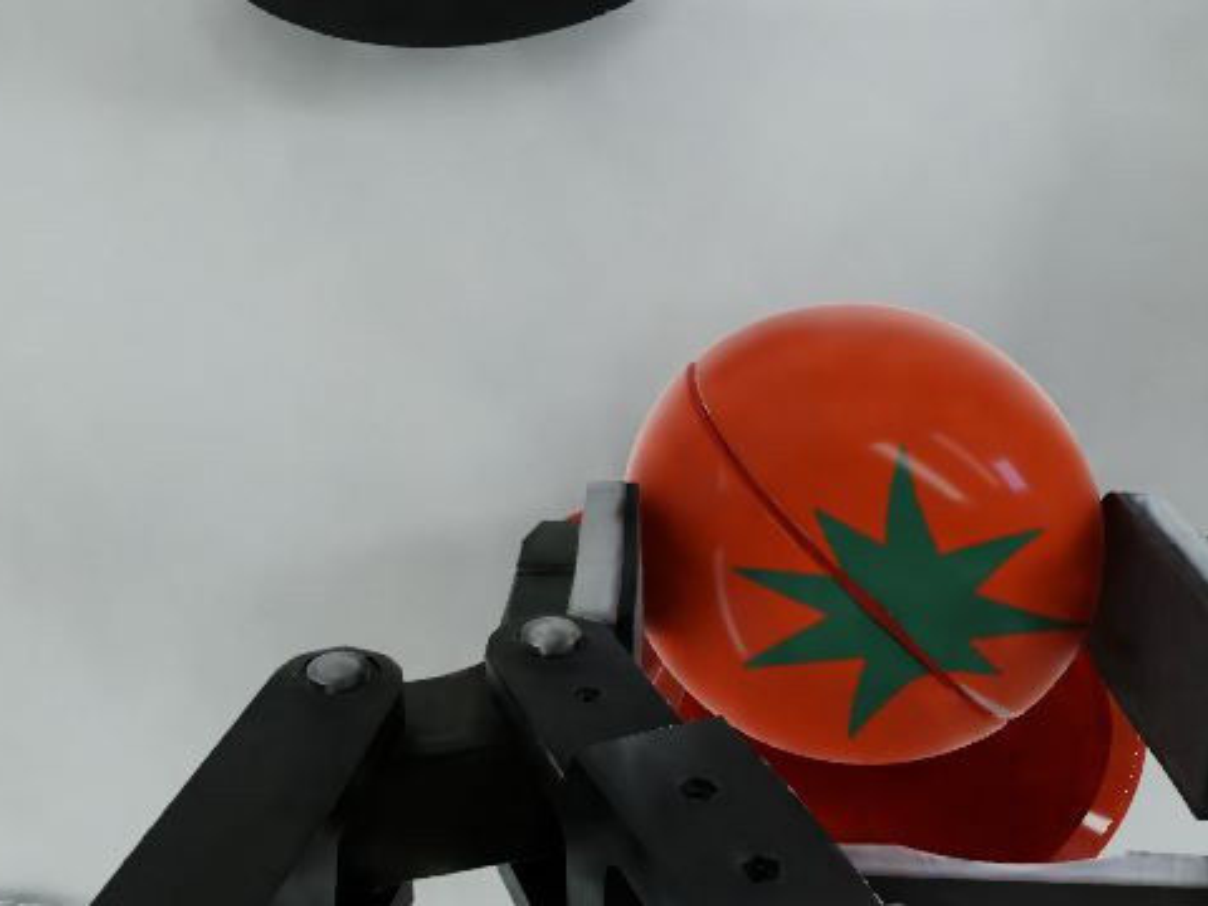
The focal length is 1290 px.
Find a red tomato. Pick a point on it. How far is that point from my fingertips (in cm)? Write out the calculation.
Where the fingertips would meet: at (856, 541), depth: about 16.6 cm
Red tomato: at (914, 585), depth: about 14.7 cm
Forward = object depth - fingertip depth = 14.7 - 16.6 = -1.9 cm
Right of the fingertips: about 0.2 cm
Down from the fingertips: about 0.4 cm
Straight-line distance = sqrt(forward^2 + right^2 + down^2) = sqrt((-1.9)^2 + 0.2^2 + 0.4^2) = 2.0 cm
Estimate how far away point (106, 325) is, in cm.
29.9
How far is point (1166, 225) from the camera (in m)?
0.28
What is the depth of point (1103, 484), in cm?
30.0
